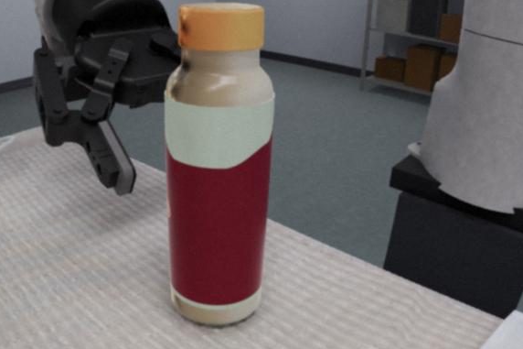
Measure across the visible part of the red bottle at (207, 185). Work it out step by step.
Physical size: about 5.1 cm
Edges: (166, 185), (268, 187)
Apparent size = sqrt((268 - 166)^2 + (187 - 185)^2) = 102 px
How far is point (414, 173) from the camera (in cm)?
41.7
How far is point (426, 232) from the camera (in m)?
0.409
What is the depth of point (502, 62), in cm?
33.9
